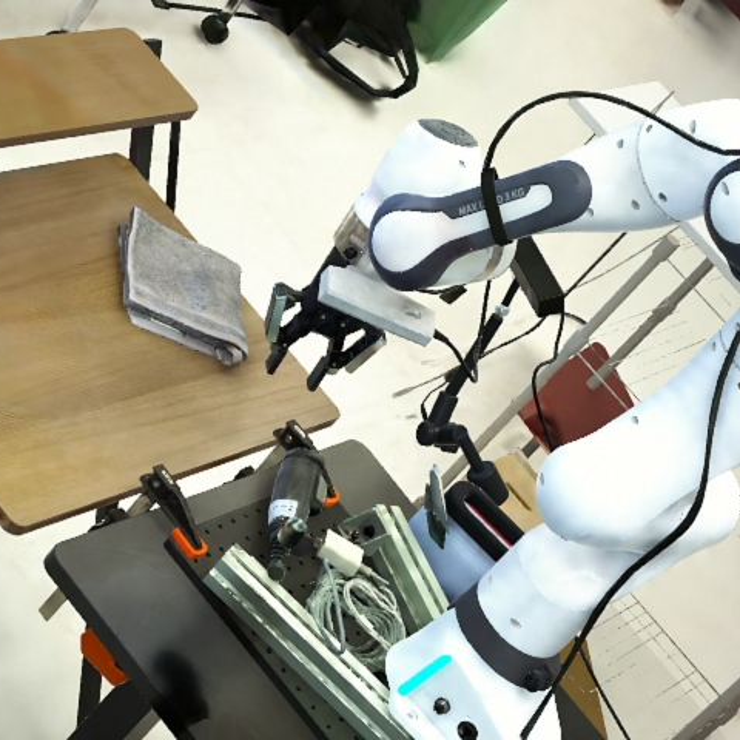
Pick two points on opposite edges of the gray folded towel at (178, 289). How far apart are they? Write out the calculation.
Actual size ≈ 17.1 cm
Edge pixels: (120, 257), (244, 326)
Apparent size = √((244 - 120)² + (326 - 257)²) = 142 px
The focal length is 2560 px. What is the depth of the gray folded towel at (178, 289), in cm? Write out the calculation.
Distance = focal length × actual size / apparent size = 2560 × 17.1 / 142 = 308.3 cm
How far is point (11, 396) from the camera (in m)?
2.755
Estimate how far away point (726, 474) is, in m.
2.593
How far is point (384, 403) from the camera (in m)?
4.616
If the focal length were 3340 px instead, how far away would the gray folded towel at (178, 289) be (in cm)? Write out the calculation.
Distance = focal length × actual size / apparent size = 3340 × 17.1 / 142 = 402.2 cm
